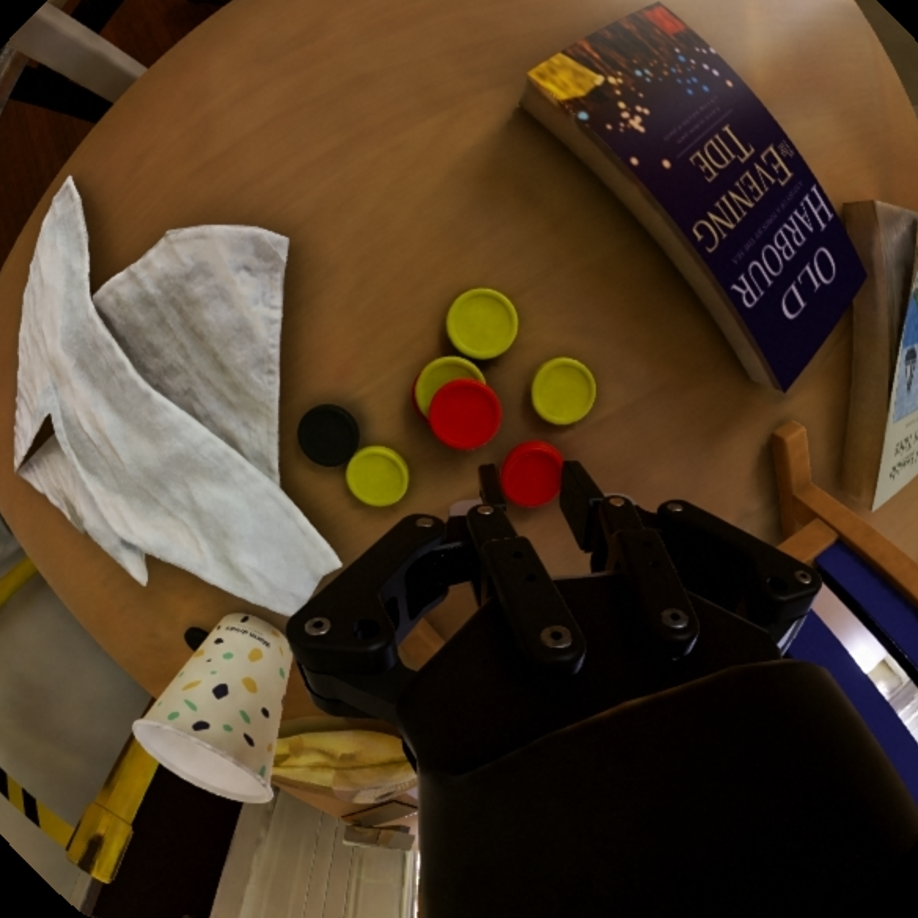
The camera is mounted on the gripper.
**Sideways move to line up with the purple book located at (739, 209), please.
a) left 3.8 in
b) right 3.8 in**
b

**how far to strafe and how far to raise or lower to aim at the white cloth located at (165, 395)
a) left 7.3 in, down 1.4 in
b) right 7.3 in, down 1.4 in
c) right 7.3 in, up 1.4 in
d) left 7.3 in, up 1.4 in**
d

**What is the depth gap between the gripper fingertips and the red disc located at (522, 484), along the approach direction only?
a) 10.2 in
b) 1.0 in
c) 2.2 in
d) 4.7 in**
b

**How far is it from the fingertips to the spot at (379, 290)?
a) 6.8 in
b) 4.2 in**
b

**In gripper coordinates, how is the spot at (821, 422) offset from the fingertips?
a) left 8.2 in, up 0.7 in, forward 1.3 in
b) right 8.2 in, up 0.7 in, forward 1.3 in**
b

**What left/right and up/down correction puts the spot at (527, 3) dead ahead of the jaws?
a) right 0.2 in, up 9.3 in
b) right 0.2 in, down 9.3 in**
a

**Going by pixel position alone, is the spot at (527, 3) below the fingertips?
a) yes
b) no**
b

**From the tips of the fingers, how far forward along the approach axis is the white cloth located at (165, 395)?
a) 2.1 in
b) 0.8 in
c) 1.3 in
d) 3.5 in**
c

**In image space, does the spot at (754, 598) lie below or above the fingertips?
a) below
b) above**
a

